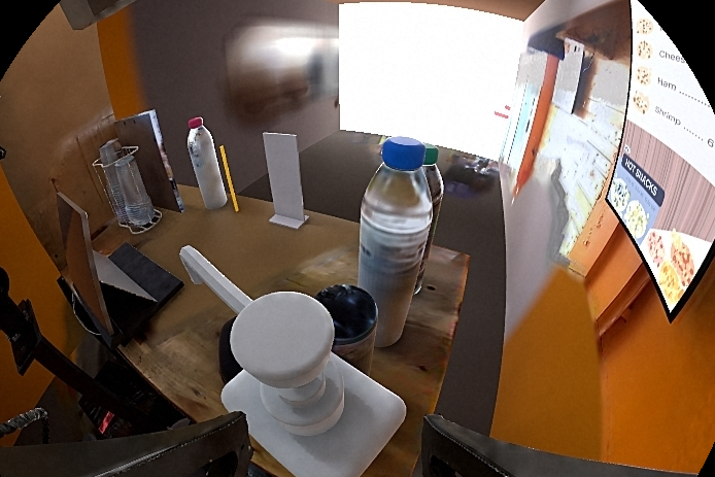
which direction should the robot hand go, and how much, to face the white sign stand at pixel x=290, y=200 straight on
Report lengths in cm. Reply in plain English.
The in-plane displacement between the gripper axis and the white sign stand at pixel x=290, y=200 amounts to 9.5cm to the left and 14.1cm up.
which direction should the robot hand go, and how much, to face pixel x=319, y=298 straight on
Report lengths in cm. Reply in plain English.
The in-plane displacement between the gripper axis and pixel x=319, y=298 amounts to 1.4cm to the left and 2.5cm up.
which direction should the robot hand go, and how much, to face pixel x=427, y=167 straight on
Report lengths in cm. Reply in plain English.
The in-plane displacement between the gripper axis and pixel x=427, y=167 amounts to 7.7cm to the right and 13.4cm up.
which direction should the robot hand go, and how much, to face pixel x=368, y=321 straight on
Report lengths in cm. Reply in plain English.
The in-plane displacement between the gripper axis and pixel x=368, y=321 amounts to 1.6cm to the right and 1.3cm up.
find the forward offset of the white sign stand at pixel x=290, y=200 from the fingertips along the gripper's axis
Report lengths in cm. Reply in plain English.
The fingertips would draw even with the white sign stand at pixel x=290, y=200 after a forward move of 38.8cm.
How far is the flat rectangular panel at pixel x=117, y=301 in front of your fingers, counting only the direction they point? Report lengths in cm. Reply in plain English.
Depth-wise, along the approach, the flat rectangular panel at pixel x=117, y=301 lies in front of the fingers by 25.0cm.
Operator check: the flat rectangular panel at pixel x=117, y=301 left or right of TCP? Reply in plain English.
Relative to my fingers, the flat rectangular panel at pixel x=117, y=301 is on my left.
